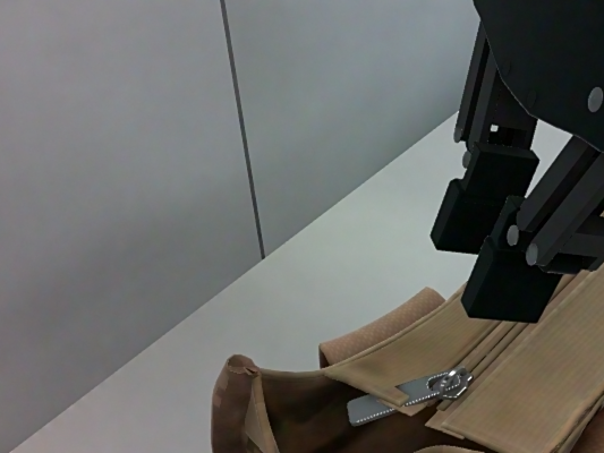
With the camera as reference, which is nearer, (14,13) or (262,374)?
(262,374)

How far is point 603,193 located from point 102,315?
44.1 centimetres

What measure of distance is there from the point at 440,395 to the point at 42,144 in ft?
1.008

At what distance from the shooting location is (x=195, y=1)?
1.704 ft

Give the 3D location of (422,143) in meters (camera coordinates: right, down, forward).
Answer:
(0.102, -0.071, 0.733)

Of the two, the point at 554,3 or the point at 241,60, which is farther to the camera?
the point at 241,60

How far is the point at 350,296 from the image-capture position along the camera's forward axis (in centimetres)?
58.9

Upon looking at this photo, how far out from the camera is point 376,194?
680mm

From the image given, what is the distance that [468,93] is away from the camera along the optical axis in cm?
22.9

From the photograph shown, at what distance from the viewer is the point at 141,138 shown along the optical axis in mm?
529

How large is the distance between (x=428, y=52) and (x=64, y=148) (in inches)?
14.22

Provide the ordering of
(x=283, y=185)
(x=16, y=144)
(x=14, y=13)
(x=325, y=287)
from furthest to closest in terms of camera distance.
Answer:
1. (x=283, y=185)
2. (x=325, y=287)
3. (x=16, y=144)
4. (x=14, y=13)

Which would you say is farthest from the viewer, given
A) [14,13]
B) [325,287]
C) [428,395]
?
[325,287]

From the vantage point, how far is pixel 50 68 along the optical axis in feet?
1.531

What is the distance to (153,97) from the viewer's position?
52.4cm

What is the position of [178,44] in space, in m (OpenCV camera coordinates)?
(-0.075, -0.110, 0.522)

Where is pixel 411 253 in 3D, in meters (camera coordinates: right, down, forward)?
(0.079, 0.019, 0.619)

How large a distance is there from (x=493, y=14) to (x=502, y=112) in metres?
0.025

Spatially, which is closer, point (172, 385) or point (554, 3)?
point (554, 3)

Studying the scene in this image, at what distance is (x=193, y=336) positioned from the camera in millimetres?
572

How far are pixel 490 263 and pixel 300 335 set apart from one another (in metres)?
0.368

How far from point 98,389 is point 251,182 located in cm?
17.9

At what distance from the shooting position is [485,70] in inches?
8.70
